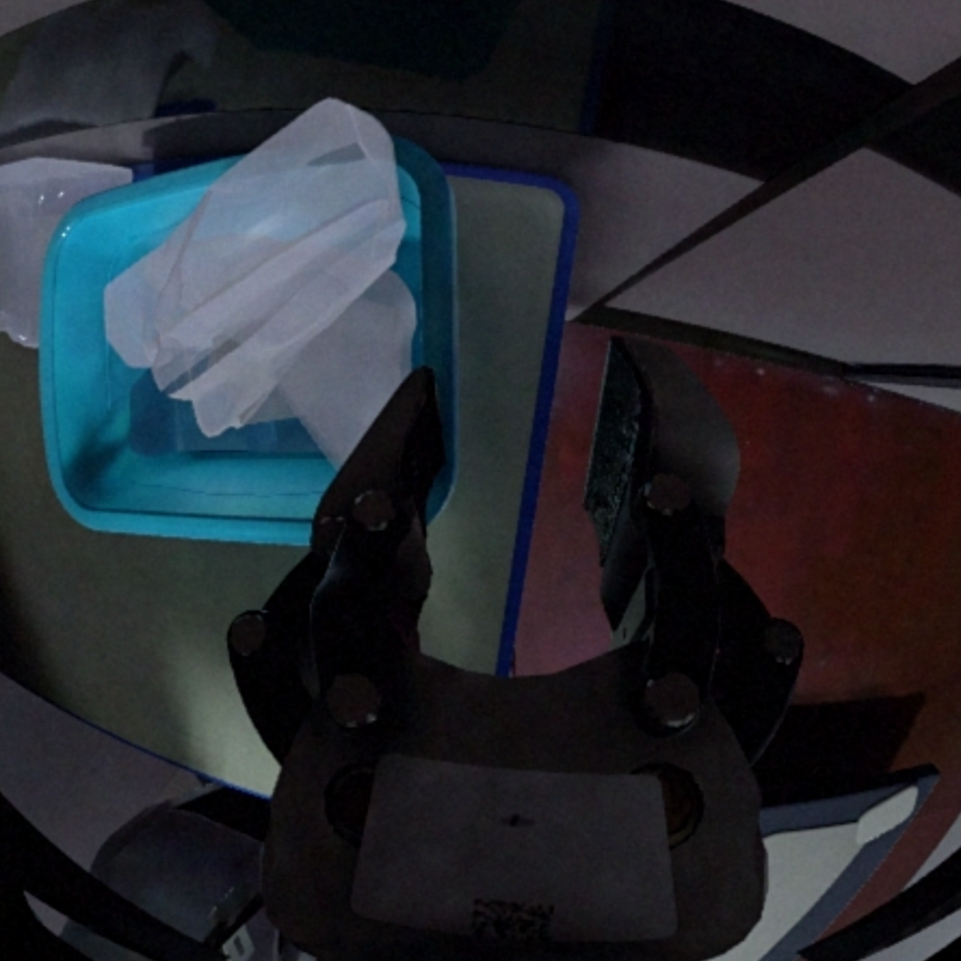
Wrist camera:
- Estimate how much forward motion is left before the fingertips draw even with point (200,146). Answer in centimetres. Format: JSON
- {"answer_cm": 18.7}
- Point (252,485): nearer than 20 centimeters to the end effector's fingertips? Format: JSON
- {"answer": true}
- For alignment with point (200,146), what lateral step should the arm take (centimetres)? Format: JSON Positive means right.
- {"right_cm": -19.1}
